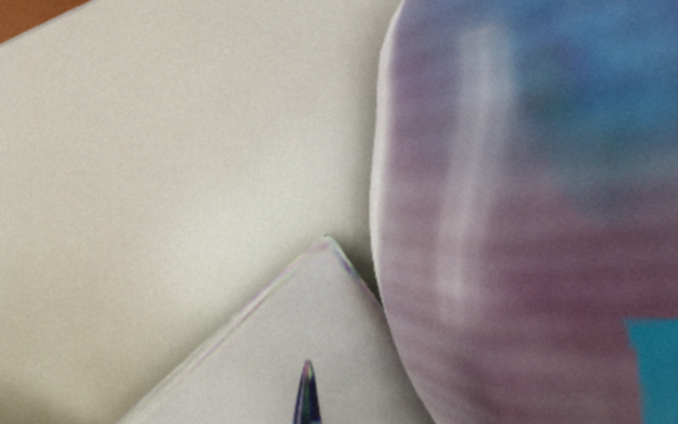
Find the real distance, not the image one, between pixel (677, 274) and pixel (363, 373).
A: 3 in
B: 4 in
Answer:
A
How far off is pixel (404, 97) from whoever took this picture?
A: 6 in
B: 3 in
Answer:
B
Guess how far pixel (363, 373) is from the lens.
A: 4 in
B: 2 in
Answer:
A
distance camera pixel (400, 196)
A: 2 in
B: 4 in
Answer:
B
Distance of pixel (677, 274) from camera < 5 in?
A: Yes
B: No
Answer:
A
